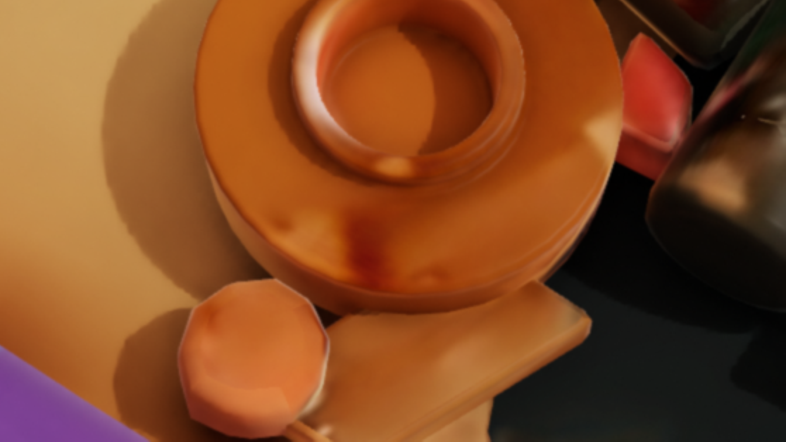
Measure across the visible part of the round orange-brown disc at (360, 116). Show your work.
Physical size ~ 14.9 cm
Edge pixels: (204, 156), (616, 53)
Size in the image = sqrt((616 - 204)**2 + (156 - 53)**2) = 425 px
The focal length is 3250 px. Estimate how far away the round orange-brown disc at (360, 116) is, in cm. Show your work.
Depth = focal length * physical size / size in the image = 3250 * 14.9 / 425 = 113.9 cm
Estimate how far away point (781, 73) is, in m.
1.11
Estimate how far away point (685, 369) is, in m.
1.14
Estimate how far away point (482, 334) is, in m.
1.12
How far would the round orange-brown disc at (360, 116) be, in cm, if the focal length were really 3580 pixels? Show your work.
Depth = focal length * physical size / size in the image = 3580 * 14.9 / 425 = 125.5 cm
